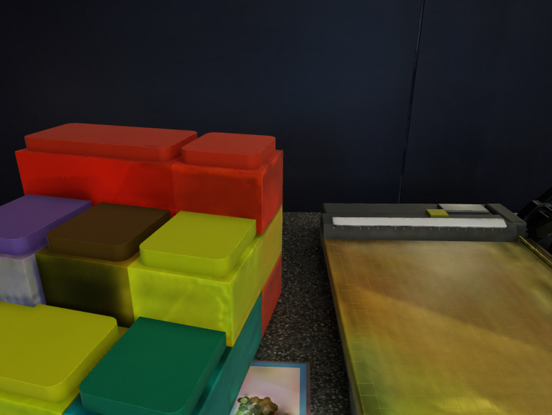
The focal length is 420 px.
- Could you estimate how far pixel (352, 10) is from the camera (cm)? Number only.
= 69.9
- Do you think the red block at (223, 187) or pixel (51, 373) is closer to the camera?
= pixel (51, 373)
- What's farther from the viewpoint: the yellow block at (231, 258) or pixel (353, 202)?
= pixel (353, 202)
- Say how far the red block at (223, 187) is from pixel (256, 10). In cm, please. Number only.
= 40.8
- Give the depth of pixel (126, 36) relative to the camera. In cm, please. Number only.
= 71.4
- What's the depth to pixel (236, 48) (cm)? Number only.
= 72.1
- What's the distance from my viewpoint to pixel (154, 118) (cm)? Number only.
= 76.6
